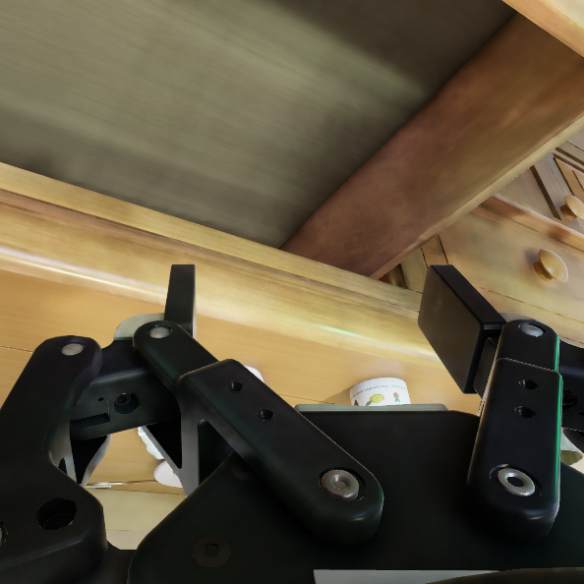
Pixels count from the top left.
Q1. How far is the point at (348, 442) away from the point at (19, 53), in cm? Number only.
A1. 44

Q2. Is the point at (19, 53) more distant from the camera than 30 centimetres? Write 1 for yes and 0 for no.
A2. 1

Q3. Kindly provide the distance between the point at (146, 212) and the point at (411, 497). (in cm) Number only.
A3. 32

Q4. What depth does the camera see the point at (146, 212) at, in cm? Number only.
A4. 37

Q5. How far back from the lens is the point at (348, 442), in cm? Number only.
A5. 10

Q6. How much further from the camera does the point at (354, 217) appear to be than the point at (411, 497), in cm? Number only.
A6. 48

